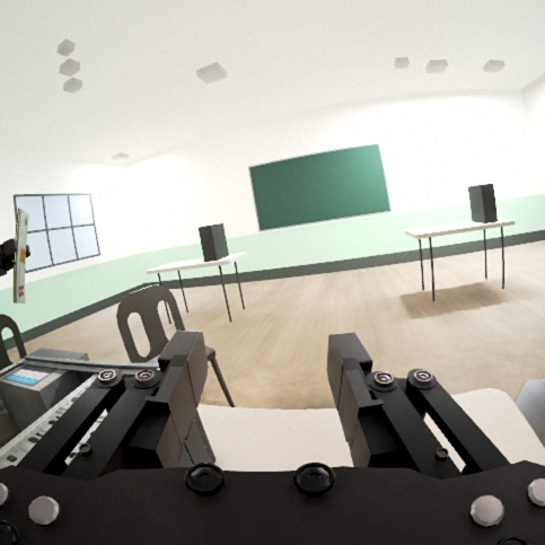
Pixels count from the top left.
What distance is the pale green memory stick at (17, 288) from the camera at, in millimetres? 280 millimetres.
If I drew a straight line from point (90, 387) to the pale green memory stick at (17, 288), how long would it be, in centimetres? 37.1 centimetres.
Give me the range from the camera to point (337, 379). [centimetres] 7.6 centimetres.
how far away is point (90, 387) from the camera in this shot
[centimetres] 5.5 centimetres.
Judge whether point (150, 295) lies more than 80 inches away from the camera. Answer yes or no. No.
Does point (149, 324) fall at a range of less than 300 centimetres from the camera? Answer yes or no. Yes.
